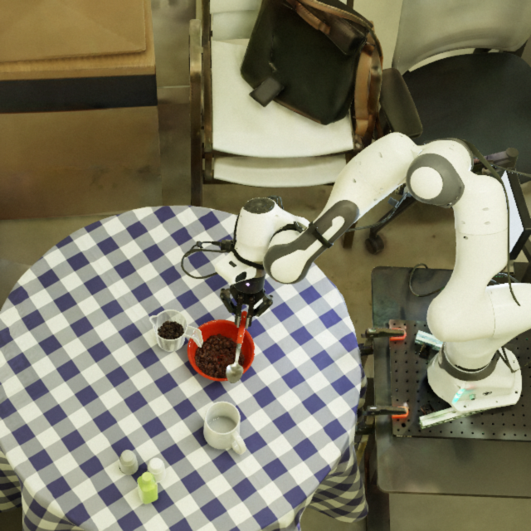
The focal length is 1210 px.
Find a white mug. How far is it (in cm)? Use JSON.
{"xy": [215, 421], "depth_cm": 289.5}
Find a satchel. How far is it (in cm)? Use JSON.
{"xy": [309, 69], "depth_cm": 352.0}
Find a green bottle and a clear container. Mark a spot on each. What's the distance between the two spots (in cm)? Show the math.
Green bottle: pixel (148, 481), depth ≈ 270.4 cm
Clear container: pixel (166, 343), depth ≈ 292.4 cm
Offset in the image plane ≈ 29.6 cm
Depth offset = 292.4 - 270.4 = 22.0 cm
Total distance = √(offset in the image plane² + depth offset²) = √(29.6² + 22.0²) = 36.9 cm
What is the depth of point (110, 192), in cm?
390.7
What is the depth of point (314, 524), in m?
3.556
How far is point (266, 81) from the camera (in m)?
3.574
